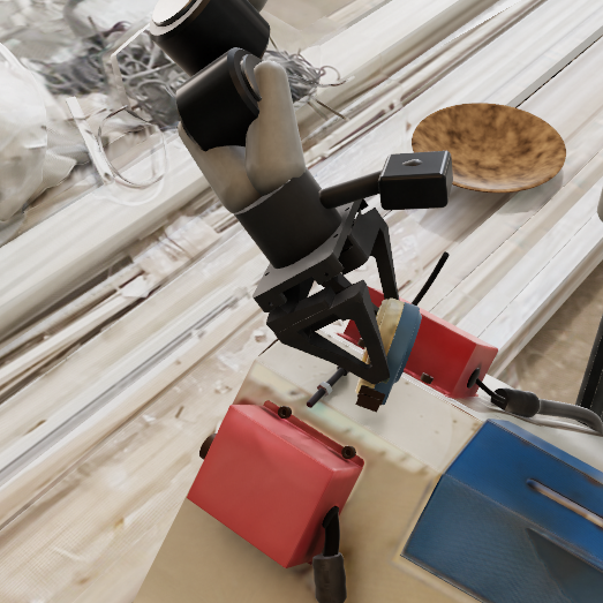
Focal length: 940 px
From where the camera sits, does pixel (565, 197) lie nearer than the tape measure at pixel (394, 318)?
No.

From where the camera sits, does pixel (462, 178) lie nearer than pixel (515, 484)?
No.

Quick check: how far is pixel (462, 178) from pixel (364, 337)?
201.8 cm.

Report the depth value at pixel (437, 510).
64.7 cm.

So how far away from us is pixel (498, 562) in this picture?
62.5 cm.

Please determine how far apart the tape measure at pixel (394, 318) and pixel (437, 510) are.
13.7 cm.

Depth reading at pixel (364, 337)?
61.2 cm.

